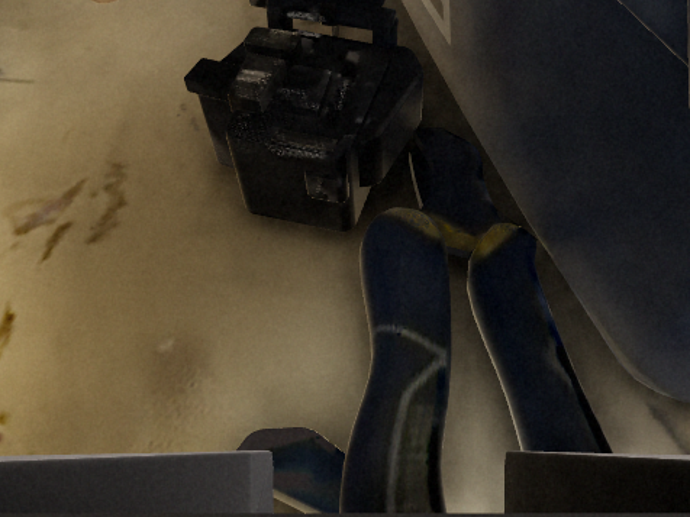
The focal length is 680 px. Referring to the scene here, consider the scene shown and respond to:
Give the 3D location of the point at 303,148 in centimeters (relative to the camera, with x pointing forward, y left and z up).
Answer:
(18.2, 1.1, 3.0)

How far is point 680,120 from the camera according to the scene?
11.3 cm

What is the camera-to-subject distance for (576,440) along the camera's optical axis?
5.98 inches

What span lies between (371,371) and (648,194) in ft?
0.24

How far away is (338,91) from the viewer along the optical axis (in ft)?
0.64

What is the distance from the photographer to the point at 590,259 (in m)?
0.17

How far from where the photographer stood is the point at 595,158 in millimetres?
147

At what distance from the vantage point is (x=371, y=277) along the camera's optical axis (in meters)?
0.17

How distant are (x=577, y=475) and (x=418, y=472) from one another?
3.11 inches

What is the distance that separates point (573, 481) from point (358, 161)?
0.442 ft

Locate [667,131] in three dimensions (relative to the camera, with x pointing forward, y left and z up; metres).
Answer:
(0.118, -0.058, 0.023)

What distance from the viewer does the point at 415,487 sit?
0.459 ft

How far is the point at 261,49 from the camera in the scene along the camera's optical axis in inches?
7.84

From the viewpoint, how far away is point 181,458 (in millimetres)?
67

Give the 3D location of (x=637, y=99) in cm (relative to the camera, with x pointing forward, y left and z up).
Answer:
(12.3, -5.5, 3.0)
